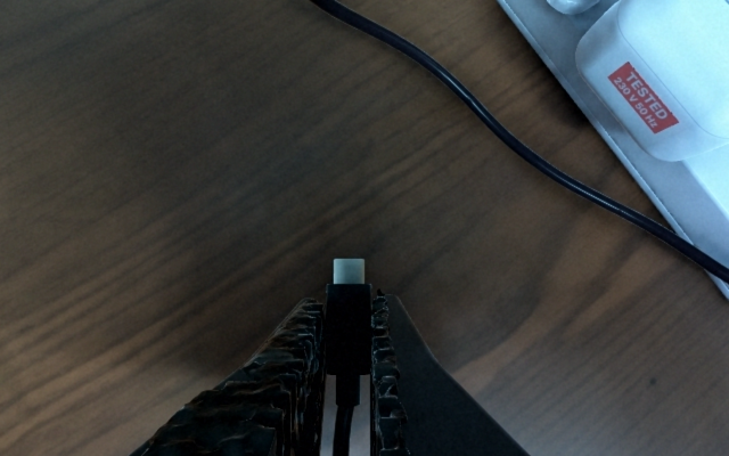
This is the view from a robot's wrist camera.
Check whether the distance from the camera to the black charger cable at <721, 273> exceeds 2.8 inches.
Yes

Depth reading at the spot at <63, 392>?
The spot at <63, 392> sits about 5.1 inches away.

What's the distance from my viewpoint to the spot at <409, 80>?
Estimated at 6.0 inches.

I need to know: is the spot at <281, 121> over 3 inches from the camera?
Yes

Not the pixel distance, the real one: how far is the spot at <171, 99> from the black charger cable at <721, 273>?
About 8.0 inches apart.

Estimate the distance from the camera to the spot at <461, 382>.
Depth: 5.4 inches.

